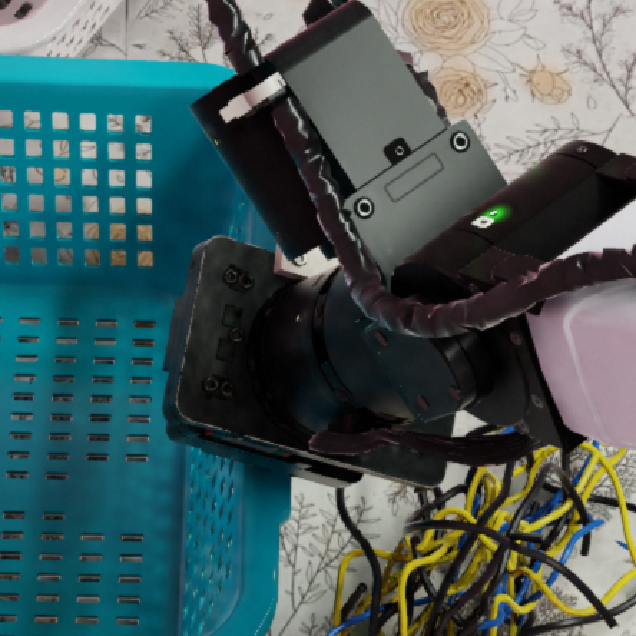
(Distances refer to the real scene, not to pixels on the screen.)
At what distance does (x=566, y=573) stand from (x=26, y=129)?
0.923 ft

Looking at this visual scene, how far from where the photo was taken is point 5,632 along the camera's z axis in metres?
1.090

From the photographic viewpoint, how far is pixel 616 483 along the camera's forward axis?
1109 millimetres

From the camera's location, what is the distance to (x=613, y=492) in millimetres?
1137

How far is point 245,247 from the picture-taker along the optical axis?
0.986m

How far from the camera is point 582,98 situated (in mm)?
1251

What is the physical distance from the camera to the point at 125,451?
113.8 cm

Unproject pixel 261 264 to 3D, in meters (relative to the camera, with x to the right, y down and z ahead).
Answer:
(-0.019, -0.018, 0.987)

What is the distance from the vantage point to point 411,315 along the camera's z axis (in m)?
0.821

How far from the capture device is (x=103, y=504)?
1124 mm

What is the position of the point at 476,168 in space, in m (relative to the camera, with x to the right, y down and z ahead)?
(0.048, -0.045, 0.884)

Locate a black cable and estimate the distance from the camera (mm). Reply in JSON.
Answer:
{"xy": [440, 633], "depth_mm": 1017}
